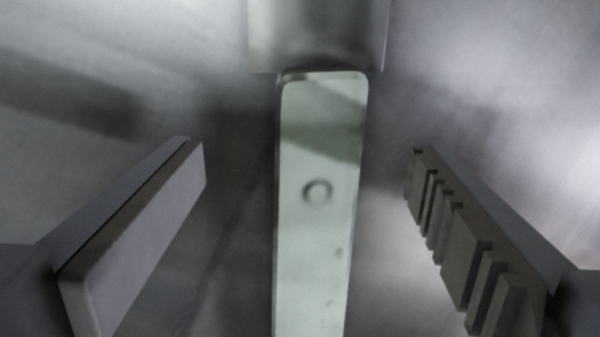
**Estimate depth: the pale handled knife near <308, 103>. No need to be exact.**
about 0.07 m

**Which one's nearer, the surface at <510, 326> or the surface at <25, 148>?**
the surface at <510, 326>

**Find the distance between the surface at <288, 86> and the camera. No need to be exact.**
about 0.07 m

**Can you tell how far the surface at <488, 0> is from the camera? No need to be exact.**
about 0.09 m

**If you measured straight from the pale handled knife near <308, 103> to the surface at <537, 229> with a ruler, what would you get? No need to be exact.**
about 0.11 m

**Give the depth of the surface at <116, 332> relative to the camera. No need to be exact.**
about 0.12 m

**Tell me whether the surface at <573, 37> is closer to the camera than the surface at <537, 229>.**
yep

